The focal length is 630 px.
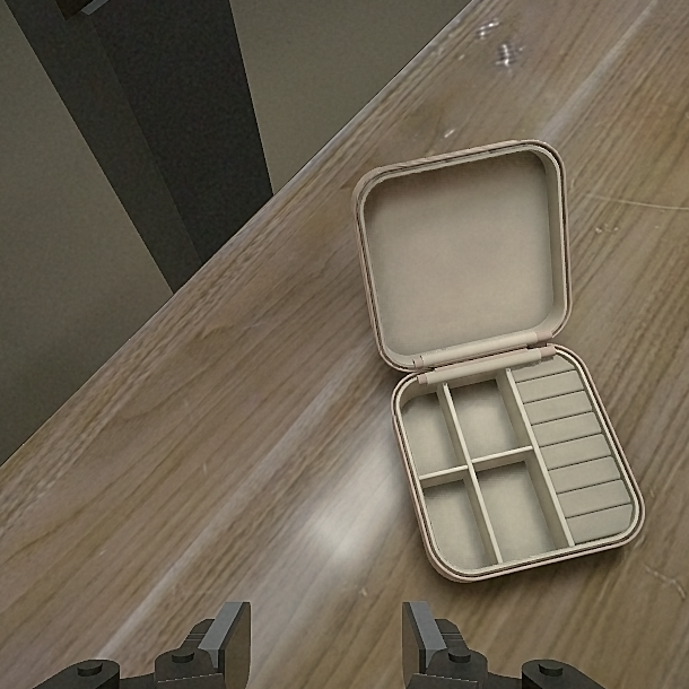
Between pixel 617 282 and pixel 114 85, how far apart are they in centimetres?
45.0

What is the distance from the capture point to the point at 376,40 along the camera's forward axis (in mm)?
1700

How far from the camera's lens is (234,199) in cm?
78.2

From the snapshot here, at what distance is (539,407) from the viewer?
306 millimetres

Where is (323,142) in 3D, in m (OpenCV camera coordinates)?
(-0.051, -0.497, 1.552)

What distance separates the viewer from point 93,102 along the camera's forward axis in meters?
0.617

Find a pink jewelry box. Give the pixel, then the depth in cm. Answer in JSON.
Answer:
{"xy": [476, 467], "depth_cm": 30.5}

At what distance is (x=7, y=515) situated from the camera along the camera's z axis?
31.9 centimetres

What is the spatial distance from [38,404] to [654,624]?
1.258 metres

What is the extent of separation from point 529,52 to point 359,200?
247mm

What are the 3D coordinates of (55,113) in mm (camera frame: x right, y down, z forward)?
(-750, -601, 1636)

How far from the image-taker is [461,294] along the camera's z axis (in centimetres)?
31.5

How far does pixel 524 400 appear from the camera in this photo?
1.010 ft

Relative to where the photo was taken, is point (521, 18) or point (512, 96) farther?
point (521, 18)

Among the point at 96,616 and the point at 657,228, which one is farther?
the point at 657,228

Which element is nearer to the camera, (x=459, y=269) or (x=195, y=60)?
(x=459, y=269)

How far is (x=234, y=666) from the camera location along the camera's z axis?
158 millimetres

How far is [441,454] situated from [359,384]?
57 millimetres
